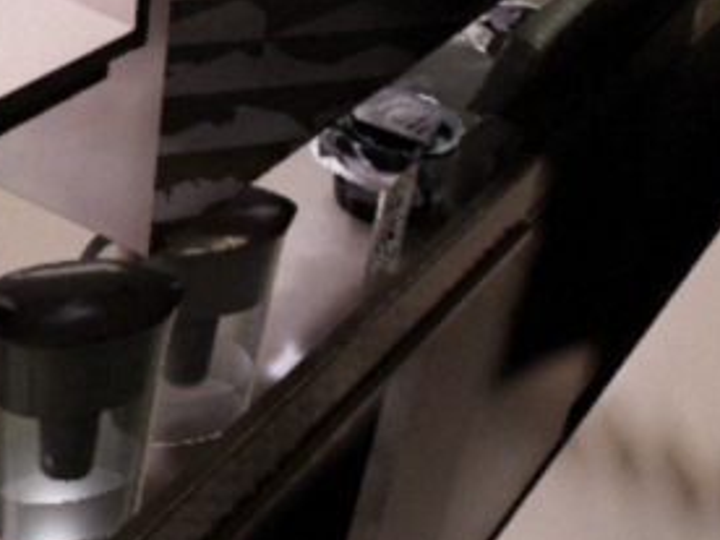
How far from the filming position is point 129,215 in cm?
96.8

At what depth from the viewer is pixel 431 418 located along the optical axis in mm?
1898

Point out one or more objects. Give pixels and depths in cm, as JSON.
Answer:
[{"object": "pitcher", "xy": [103, 405], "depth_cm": 123.7}]

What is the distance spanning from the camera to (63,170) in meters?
0.980

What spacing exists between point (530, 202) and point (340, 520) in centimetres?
50.0

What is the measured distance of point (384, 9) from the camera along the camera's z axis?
1356 mm

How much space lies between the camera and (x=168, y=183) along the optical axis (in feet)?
3.460

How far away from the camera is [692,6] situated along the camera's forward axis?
2.351m

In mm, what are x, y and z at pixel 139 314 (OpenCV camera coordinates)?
(-189, 38, 1222)

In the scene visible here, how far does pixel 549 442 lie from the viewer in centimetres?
286.1

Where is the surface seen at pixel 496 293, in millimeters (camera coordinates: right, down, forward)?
(186, 32, 1926)

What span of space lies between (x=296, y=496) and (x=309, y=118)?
57.8 cm

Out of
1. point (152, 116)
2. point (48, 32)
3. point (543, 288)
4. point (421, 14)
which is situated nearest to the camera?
point (48, 32)

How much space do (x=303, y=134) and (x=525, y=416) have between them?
147.0 centimetres

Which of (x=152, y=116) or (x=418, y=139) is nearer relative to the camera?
(x=152, y=116)

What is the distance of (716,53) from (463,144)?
1.138 m

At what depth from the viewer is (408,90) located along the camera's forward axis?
216.3cm
